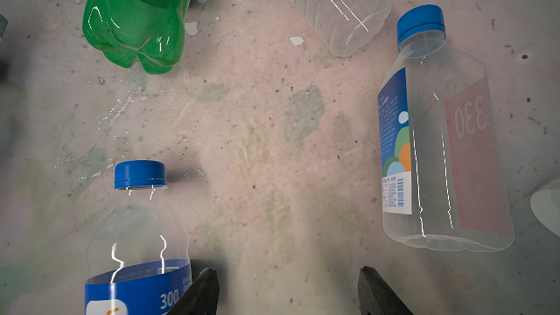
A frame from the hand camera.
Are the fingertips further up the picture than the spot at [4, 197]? No.
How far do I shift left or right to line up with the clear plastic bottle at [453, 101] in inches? 3.7 inches to the right.
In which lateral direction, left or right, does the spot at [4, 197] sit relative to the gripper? Left.
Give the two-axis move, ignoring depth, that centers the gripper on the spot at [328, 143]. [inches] 1.3 inches to the right / 0.1 inches up.
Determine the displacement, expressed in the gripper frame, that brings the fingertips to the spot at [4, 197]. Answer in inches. 8.9 inches to the left / 1.4 inches down / 3.6 inches forward.
